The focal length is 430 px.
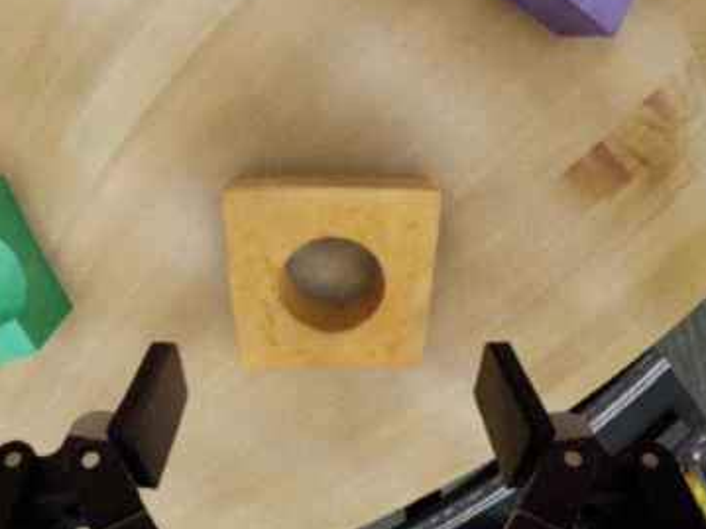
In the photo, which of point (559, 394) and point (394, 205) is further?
point (559, 394)

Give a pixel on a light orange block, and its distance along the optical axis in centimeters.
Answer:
(250,236), 14.5 centimeters

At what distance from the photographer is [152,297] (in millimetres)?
178

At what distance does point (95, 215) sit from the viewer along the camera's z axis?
15.9 centimetres

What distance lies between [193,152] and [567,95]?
146 mm

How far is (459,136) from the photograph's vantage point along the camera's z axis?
15.4cm

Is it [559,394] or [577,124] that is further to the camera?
[559,394]

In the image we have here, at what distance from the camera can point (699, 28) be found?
131mm

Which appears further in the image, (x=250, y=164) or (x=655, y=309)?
(x=655, y=309)

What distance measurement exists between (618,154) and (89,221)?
0.228 meters

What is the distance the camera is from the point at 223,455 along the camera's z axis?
22.7cm

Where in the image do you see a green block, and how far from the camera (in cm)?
(12, 307), 14.6 cm

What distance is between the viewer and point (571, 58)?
14.1cm

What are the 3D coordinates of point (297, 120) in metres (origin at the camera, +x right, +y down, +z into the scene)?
(-0.019, -0.052, 0.149)

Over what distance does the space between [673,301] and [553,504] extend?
0.193 meters

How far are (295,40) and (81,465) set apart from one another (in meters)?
0.141

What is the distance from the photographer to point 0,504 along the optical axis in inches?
2.11

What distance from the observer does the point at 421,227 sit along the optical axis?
14.7 centimetres

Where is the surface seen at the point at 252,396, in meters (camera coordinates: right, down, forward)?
(-0.050, 0.066, 0.206)
